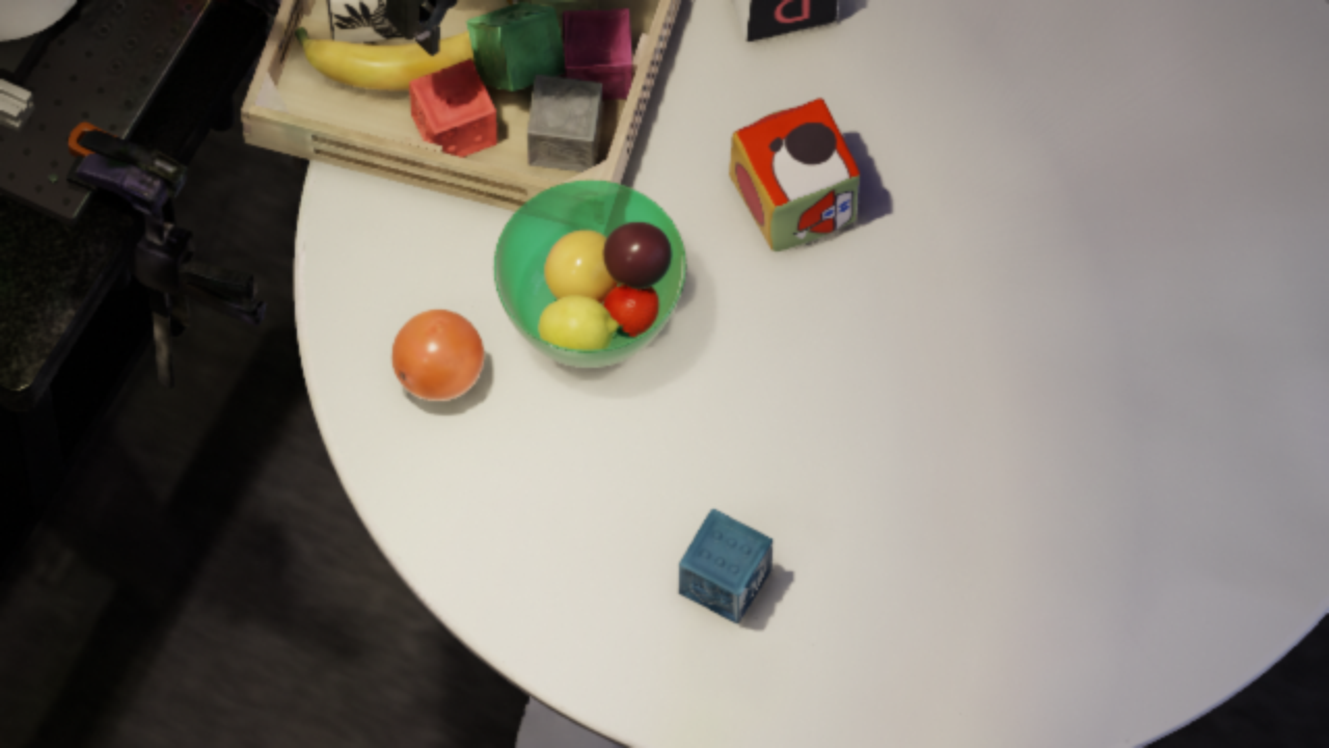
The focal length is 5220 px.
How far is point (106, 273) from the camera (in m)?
4.184
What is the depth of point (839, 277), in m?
4.133
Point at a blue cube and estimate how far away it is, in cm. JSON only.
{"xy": [725, 574], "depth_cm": 395.6}
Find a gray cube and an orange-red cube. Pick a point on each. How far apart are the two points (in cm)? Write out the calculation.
Gray cube: at (561, 125), depth ~ 413.1 cm
Orange-red cube: at (453, 111), depth ~ 413.7 cm
Offset in the image plane ~ 8.6 cm
Depth offset = 413.7 - 413.1 = 0.6 cm
Total distance = sqrt(offset in the image plane**2 + depth offset**2) = sqrt(8.6**2 + 0.6**2) = 8.6 cm
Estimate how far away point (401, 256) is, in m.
4.138
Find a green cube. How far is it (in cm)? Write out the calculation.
Pixel: (505, 38)
Opposite edges: (473, 56), (560, 37)
Span in the image = sqrt((560 - 473)**2 + (56 - 37)**2) = 89 px
True span ~ 7.3 cm
Depth = focal length * true span / span in the image = 5220 * 7.3 / 89 = 428.2 cm
